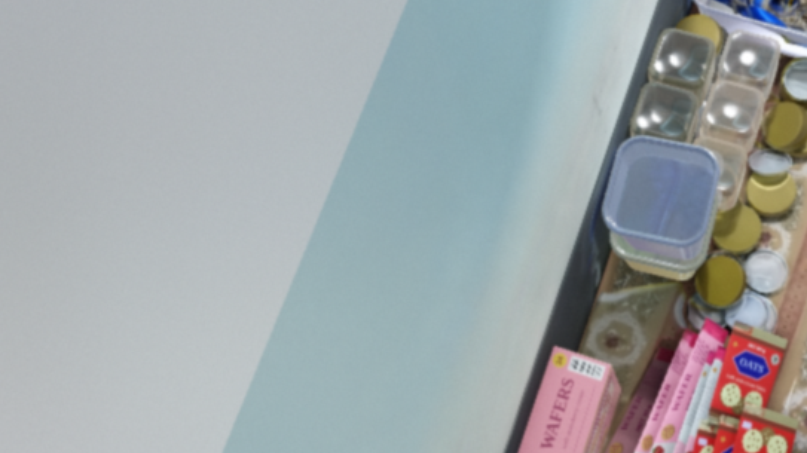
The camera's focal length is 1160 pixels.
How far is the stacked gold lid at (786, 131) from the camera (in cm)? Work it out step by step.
Real size ~ 6.0 cm
Edge pixels: (786, 101), (786, 151)
Size in the image = 151 - 101 = 50 px
Distance = focal length * real size / size in the image = 1160 * 6.0 / 50 = 139.2 cm
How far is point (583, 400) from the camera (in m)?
1.108
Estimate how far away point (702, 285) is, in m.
1.294
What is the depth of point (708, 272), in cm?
129.8
